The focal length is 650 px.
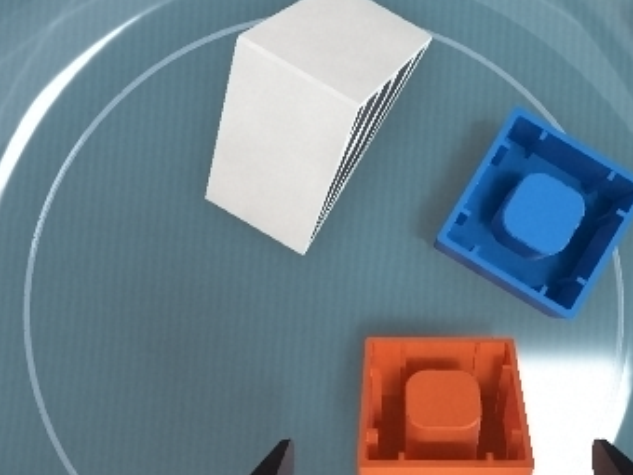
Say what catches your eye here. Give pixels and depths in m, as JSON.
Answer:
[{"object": "orange building block", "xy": [438, 466], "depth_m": 0.112}, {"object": "triangle block", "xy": [321, 43], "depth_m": 0.138}, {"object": "blue building block", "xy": [576, 198], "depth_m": 0.126}]

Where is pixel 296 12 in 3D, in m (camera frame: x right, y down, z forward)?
(-0.004, -0.048, 0.144)

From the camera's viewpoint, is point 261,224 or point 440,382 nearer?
point 440,382

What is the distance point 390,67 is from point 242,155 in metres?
0.037

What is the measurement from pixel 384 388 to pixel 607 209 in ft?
0.215

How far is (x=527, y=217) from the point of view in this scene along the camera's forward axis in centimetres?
12.7

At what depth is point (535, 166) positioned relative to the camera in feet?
0.475

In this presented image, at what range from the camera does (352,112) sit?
12.7 cm

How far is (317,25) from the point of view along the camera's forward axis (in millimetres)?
143

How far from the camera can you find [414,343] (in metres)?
0.136

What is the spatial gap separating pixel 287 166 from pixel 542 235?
0.183ft

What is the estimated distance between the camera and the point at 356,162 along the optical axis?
0.155 m

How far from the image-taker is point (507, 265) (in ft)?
0.470

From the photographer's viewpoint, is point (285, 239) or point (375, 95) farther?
point (285, 239)

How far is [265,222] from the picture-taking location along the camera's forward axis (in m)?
0.155

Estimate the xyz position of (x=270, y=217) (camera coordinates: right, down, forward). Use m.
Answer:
(-0.010, -0.005, 0.153)

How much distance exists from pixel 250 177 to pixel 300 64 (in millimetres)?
31
